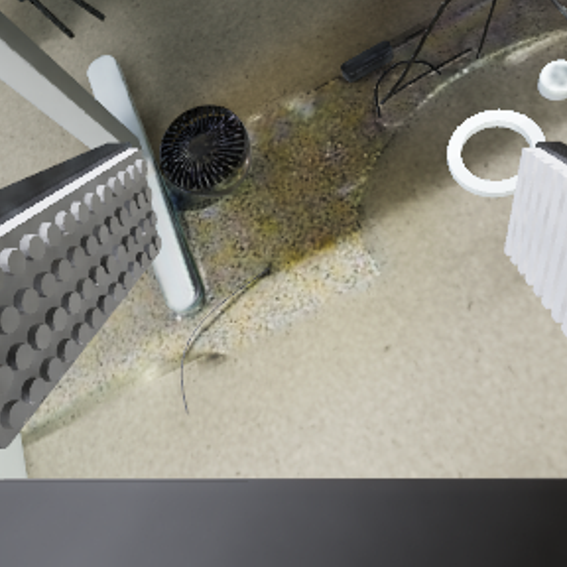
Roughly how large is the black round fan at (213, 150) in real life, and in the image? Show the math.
Physical size ~ 17.9 cm
Endpoints: (159, 150), (251, 150)
Size in pixels = 251 - 159 = 92 px
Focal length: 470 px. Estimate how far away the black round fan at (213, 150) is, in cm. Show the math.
Distance from the camera = focal length * physical size / size in pixels = 470 * 17.9 / 92 = 91.4 cm
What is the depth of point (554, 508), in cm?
2.2
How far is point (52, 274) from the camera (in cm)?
6.1
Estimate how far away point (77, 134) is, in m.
0.818
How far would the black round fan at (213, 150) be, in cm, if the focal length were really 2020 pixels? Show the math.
Distance from the camera = focal length * physical size / size in pixels = 2020 * 17.9 / 92 = 393.0 cm
